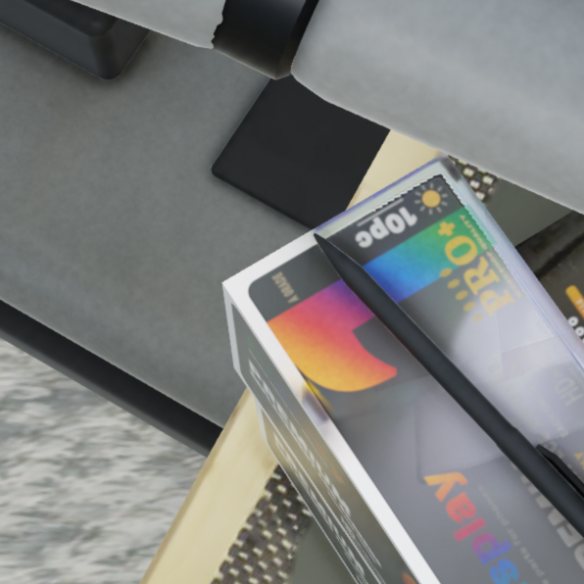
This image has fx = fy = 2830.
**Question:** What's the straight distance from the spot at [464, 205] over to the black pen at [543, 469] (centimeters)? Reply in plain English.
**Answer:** I'd say 11.0 cm.

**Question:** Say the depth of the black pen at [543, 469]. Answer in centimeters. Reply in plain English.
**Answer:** Roughly 101.1 cm from the viewpoint.

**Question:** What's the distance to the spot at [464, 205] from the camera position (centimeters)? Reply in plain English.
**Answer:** Maybe 105.9 cm.

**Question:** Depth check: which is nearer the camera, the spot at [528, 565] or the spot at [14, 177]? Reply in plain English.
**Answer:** The spot at [528, 565] is the nearer one.

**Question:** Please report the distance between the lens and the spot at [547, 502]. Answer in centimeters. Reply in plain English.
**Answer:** Its depth is about 101.7 cm.

